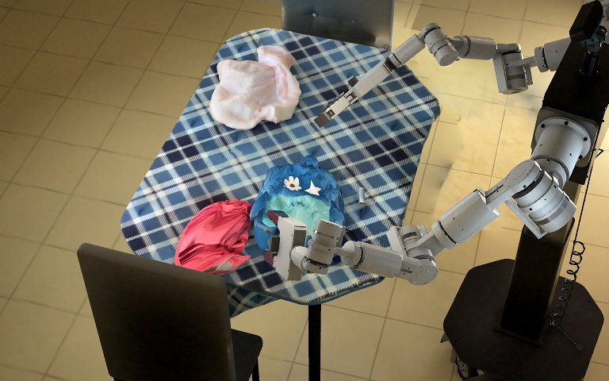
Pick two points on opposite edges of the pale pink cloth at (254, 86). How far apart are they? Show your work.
Physical span ≈ 29.6 cm
Endpoints: (212, 94), (296, 80)
Apparent span = sqrt((296 - 212)^2 + (94 - 80)^2) = 85 px
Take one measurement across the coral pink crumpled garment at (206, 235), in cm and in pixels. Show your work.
Physical span ≈ 20.4 cm
Endpoints: (181, 234), (248, 237)
Apparent span = sqrt((248 - 181)^2 + (237 - 234)^2) = 67 px
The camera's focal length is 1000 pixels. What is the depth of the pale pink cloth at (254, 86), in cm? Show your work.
Distance from the camera = focal length * physical span / apparent span = 1000 * 29.6 / 85 = 348.2 cm
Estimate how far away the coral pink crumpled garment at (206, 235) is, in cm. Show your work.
Distance from the camera = focal length * physical span / apparent span = 1000 * 20.4 / 67 = 304.5 cm
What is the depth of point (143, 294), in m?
2.780
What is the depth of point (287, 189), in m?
3.085
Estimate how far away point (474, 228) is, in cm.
259.1
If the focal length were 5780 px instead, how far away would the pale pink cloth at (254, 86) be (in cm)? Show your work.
Distance from the camera = focal length * physical span / apparent span = 5780 * 29.6 / 85 = 2012.8 cm
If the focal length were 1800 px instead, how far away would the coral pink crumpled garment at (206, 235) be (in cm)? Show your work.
Distance from the camera = focal length * physical span / apparent span = 1800 * 20.4 / 67 = 548.1 cm
